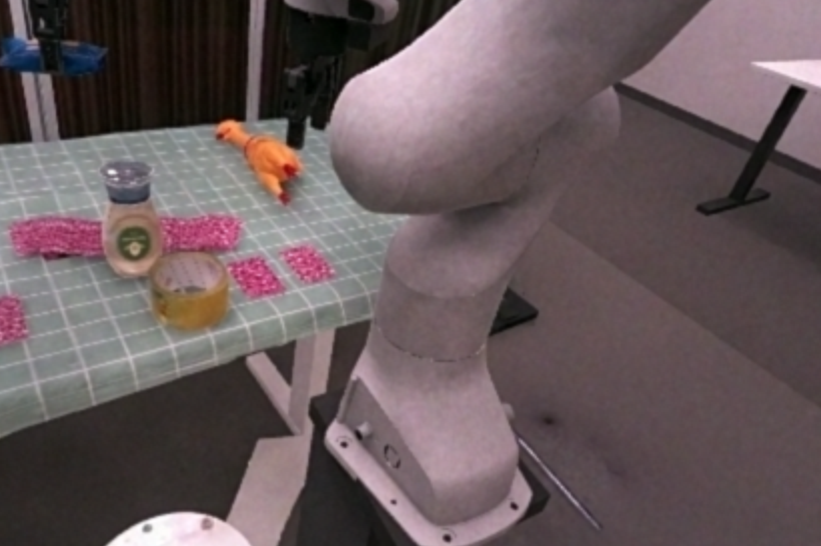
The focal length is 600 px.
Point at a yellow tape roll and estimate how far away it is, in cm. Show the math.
Location: (173, 271)
Edge pixels: (148, 291), (227, 291)
Size in pixels = 227 - 148 = 79 px
Real size: about 9.3 cm
Distance = focal length * real size / size in pixels = 600 * 9.3 / 79 = 70.6 cm
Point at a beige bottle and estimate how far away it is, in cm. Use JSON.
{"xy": [131, 225], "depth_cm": 75.8}
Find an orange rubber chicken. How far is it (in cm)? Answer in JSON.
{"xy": [261, 151], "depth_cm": 105.8}
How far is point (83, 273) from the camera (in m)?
0.80
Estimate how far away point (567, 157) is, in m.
0.45
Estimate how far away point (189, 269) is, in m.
0.79
